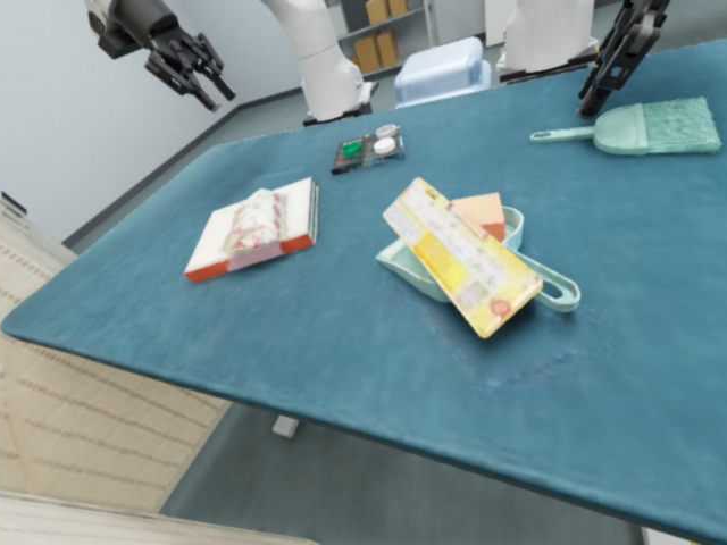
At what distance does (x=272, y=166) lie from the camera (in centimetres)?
71.6

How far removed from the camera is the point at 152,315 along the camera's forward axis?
0.453 m

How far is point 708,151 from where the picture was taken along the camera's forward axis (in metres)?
0.328

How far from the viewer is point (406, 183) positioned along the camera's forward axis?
0.481m

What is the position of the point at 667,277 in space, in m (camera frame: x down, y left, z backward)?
(0.005, -0.256, -0.251)

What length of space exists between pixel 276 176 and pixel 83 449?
2.753 ft

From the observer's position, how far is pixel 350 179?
54.8 centimetres

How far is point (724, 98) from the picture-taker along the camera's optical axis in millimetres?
381

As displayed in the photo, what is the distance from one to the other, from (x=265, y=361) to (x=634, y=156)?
19.43 inches

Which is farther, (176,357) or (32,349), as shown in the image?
(32,349)

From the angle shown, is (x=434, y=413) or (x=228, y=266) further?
(x=228, y=266)

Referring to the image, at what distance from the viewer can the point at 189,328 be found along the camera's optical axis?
405mm

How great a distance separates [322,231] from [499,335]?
0.967 ft

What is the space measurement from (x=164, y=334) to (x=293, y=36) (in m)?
0.689

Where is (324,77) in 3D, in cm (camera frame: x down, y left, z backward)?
(-47.4, 9.5, -74.5)

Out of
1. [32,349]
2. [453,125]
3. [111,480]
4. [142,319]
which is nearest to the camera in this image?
[142,319]

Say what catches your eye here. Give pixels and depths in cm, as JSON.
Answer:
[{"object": "black printed box", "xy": [337, 164], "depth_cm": 58.1}, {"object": "green hand broom", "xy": [641, 119], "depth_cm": 38.7}, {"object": "yellow box", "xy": [471, 257], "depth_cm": 26.6}]

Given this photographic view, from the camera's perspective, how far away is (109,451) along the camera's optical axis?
2.729 ft
